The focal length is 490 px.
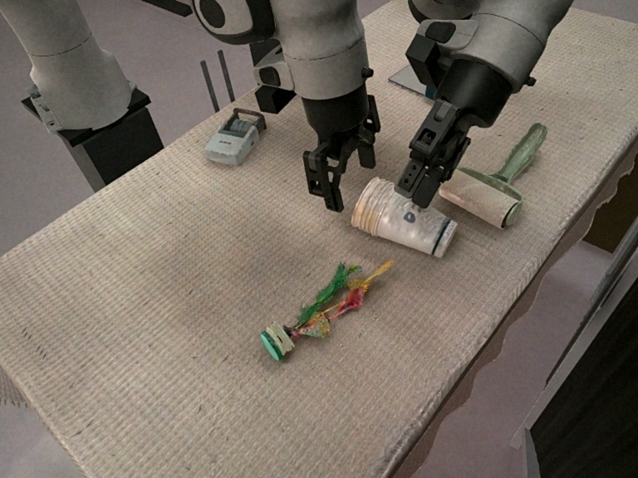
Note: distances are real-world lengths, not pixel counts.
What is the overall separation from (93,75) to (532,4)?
0.700 metres

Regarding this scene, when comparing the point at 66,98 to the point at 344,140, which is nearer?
the point at 344,140

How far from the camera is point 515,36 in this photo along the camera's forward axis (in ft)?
1.643

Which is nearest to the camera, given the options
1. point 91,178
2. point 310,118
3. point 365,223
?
point 310,118

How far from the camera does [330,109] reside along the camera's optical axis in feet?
1.746

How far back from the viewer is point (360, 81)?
0.518 meters

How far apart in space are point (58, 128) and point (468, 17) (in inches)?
28.26

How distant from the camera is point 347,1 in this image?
458 millimetres

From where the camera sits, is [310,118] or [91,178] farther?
[91,178]

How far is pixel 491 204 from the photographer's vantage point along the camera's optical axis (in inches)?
25.39

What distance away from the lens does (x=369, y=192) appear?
0.630 meters

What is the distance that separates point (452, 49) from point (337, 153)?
0.169 meters

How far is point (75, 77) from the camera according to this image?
825 millimetres

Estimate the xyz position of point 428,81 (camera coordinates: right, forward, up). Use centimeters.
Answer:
(13.3, 59.6, 19.2)

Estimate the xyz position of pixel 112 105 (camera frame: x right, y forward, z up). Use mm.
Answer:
(-375, 887, 243)

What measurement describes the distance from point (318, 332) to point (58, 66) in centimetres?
62.8

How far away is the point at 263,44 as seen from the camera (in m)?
1.168

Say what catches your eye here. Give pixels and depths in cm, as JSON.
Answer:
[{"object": "lint roller", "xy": [505, 205], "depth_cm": 63.7}, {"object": "date stamp", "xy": [241, 139], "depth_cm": 79.8}]
